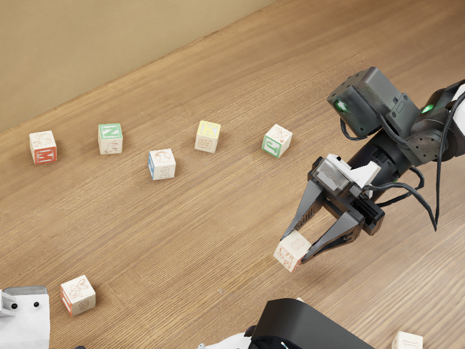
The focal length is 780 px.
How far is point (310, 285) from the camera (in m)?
0.988
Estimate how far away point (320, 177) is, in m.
0.841
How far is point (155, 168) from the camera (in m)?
1.045
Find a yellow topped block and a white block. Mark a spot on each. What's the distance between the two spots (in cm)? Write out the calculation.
Yellow topped block: at (205, 136), depth: about 109.2 cm
White block: at (40, 147), depth: about 103.2 cm
Offset in the image plane: about 21.6 cm
Depth offset = 109.2 - 103.2 = 6.0 cm
Straight-line distance = sqrt(offset in the image plane^2 + depth offset^2) = sqrt(21.6^2 + 6.0^2) = 22.4 cm
